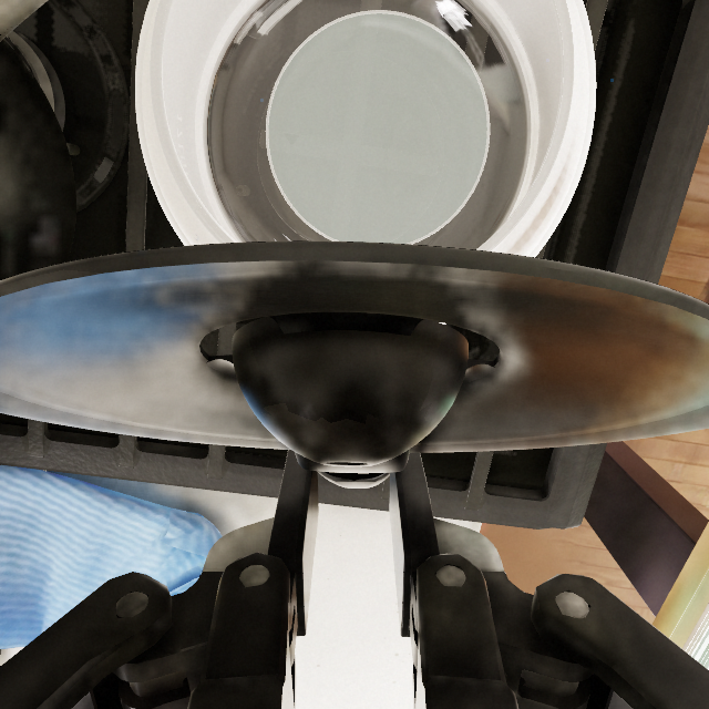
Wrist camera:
distance camera to pixel (x=422, y=645):
3.2 in
pixel (x=464, y=515) / pixel (x=707, y=206) distance:
48.1 in
pixel (x=689, y=460) depth from viewpoint:
54.9 in
pixel (x=408, y=584) camera range:
4.0 in
depth of pixel (x=464, y=515):
12.9 in
pixel (x=663, y=603) depth estimate:
24.1 in
greater camera distance (pixel (x=707, y=206), pixel (x=604, y=240)):
Pixel (x=707, y=206)
